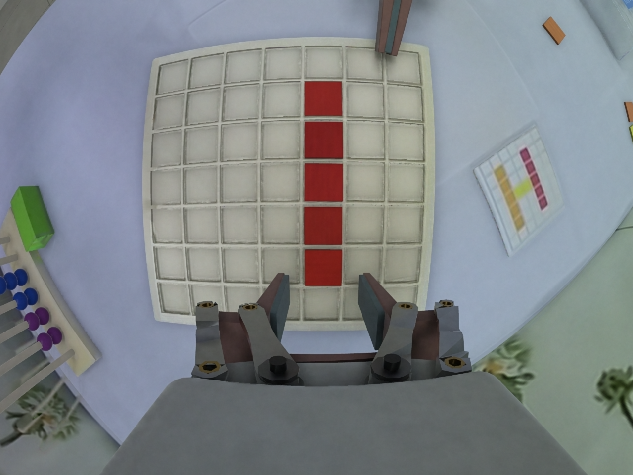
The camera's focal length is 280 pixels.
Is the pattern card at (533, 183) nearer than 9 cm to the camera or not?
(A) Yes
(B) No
B

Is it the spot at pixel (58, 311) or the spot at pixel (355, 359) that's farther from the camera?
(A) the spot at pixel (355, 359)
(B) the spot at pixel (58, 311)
B

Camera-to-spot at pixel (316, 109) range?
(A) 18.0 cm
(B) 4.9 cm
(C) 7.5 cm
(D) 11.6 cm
A

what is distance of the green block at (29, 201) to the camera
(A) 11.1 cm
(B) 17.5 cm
B

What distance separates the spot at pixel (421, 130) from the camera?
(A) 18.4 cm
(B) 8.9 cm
A

